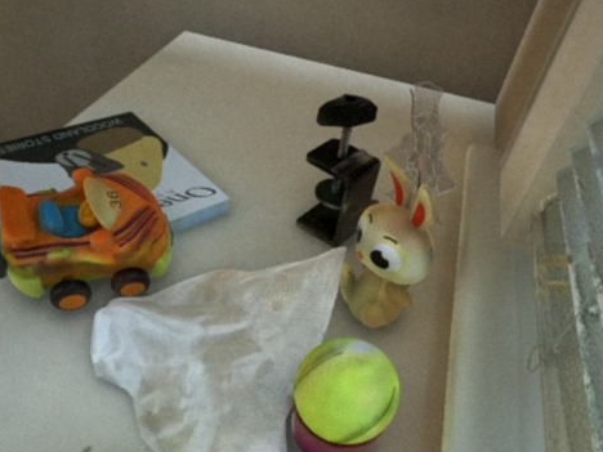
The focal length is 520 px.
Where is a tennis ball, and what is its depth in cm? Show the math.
Location: (334, 375)
Endpoints: (293, 390), (399, 390)
Span in pixels = 399 - 293 = 106 px
Actual span ~ 5.9 cm
Distance = focal length * actual span / span in pixels = 520 * 5.9 / 106 = 28.9 cm
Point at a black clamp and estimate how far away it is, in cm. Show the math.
Location: (361, 174)
Endpoints: (323, 240), (360, 96)
Span in pixels = sqrt((360 - 323)**2 + (240 - 96)**2) = 149 px
Actual span ~ 12.9 cm
Distance = focal length * actual span / span in pixels = 520 * 12.9 / 149 = 45.0 cm
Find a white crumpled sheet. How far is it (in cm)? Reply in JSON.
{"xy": [193, 397], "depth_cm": 34.3}
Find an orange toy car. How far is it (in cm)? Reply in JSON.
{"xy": [45, 244], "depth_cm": 35.8}
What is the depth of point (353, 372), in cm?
28.0
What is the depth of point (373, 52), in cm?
73.5
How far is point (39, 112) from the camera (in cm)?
94.8
